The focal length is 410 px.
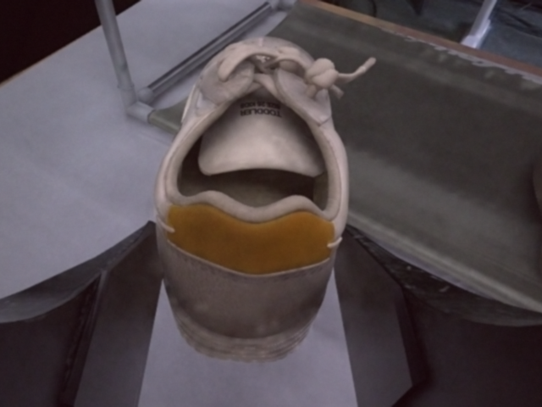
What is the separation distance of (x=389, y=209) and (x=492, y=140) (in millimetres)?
139

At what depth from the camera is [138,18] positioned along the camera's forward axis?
0.48m

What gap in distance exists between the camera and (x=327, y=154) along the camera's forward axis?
5.06 inches

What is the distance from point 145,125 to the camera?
368 millimetres

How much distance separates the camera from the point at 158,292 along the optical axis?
13.7 centimetres

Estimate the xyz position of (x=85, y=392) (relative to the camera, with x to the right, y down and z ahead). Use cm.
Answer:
(-3.7, 3.7, 7.9)

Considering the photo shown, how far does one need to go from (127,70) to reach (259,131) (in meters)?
0.25

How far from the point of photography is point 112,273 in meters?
0.09

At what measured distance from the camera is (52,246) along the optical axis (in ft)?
0.94

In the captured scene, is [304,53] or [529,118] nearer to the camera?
[304,53]

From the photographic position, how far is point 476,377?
0.06m

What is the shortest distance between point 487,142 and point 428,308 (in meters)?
0.35

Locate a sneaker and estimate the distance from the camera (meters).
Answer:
(275, 148), 0.139 meters

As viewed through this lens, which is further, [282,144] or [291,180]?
[291,180]

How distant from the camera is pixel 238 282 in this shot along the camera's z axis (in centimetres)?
10.7

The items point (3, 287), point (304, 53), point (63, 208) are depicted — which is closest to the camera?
point (304, 53)

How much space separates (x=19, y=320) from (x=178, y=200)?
0.177 feet

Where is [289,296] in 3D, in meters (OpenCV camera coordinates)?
(0.005, 0.025, 0.112)
